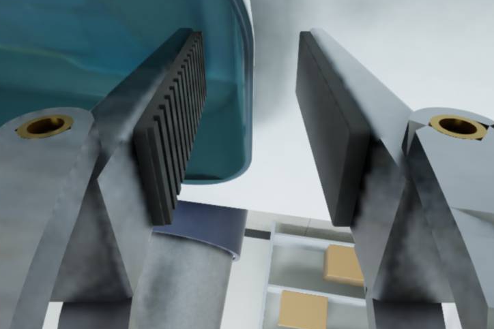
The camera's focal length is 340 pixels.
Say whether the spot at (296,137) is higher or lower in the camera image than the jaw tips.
The spot at (296,137) is lower in the camera image.
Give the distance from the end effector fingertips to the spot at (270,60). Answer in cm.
7.6 centimetres, roughly.
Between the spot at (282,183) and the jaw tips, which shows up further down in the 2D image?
The spot at (282,183) is further down in the 2D image.
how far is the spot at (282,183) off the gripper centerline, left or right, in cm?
Estimate: 3.0 centimetres to the right.
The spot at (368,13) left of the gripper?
no
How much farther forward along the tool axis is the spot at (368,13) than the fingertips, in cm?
About 4.9 centimetres, forward only.
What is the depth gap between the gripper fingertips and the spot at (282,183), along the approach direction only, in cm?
Around 14.9 centimetres to go.
